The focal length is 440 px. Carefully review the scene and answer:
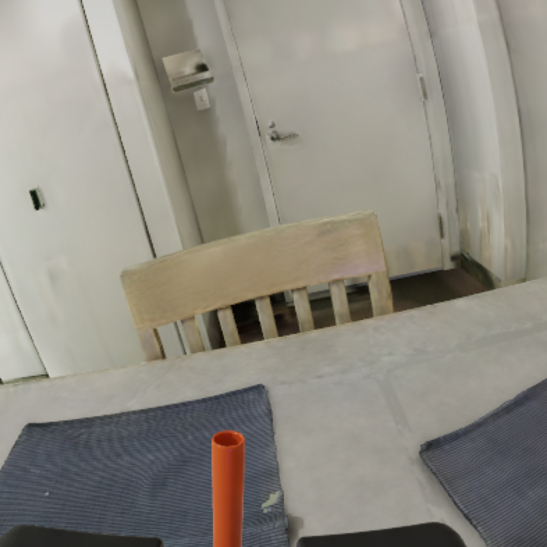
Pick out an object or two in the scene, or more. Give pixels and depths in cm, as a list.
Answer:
- chair (327, 254): 69.1 cm
- orange straw (231, 525): 10.5 cm

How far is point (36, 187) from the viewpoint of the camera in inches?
65.04

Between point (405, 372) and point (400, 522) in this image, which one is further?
point (405, 372)

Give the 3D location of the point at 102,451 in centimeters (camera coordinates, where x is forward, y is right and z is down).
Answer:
(43.6, -18.7, 20.0)

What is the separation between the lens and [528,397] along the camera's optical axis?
0.394m

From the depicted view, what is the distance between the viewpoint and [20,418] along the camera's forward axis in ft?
1.706

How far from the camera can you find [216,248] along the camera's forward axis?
67.5cm

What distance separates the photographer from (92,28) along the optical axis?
1457 mm

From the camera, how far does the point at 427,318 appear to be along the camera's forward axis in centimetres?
59.1

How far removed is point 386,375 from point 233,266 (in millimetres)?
301

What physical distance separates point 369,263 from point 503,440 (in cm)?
38.1

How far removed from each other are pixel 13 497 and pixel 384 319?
20.76 inches

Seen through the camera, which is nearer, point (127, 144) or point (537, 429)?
point (537, 429)

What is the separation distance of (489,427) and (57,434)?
0.490 meters

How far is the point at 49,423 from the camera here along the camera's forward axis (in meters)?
0.497

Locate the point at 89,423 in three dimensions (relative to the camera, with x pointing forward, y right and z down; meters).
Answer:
(0.489, -0.225, 0.188)

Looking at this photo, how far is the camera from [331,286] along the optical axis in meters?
0.701

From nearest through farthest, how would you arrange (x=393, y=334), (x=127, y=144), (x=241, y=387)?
(x=241, y=387) < (x=393, y=334) < (x=127, y=144)
